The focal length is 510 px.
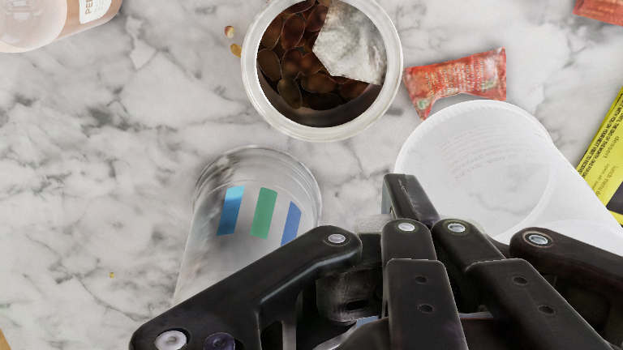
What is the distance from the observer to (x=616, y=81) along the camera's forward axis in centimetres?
33.4

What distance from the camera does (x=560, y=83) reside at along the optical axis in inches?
13.18

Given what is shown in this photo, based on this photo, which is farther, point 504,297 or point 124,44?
point 124,44

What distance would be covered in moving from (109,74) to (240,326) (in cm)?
28.7

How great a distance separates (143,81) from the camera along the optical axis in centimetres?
33.5

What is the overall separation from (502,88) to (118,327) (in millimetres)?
354

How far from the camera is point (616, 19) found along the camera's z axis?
0.31m

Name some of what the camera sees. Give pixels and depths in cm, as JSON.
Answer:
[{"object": "open cylindrical container", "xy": [324, 90], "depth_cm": 31.8}]

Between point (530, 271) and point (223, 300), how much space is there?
0.06 metres

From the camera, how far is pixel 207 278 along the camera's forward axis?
252mm

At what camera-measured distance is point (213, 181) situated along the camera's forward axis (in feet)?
1.11

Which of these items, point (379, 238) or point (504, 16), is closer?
point (379, 238)

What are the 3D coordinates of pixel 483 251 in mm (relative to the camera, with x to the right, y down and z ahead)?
(39, 17, 115)

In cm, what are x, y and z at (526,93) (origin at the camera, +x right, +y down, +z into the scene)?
(14.4, -5.4, 33.8)

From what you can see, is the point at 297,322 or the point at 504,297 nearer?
the point at 504,297

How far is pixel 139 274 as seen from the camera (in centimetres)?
40.1

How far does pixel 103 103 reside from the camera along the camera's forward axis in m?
0.34

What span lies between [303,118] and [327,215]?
0.301ft
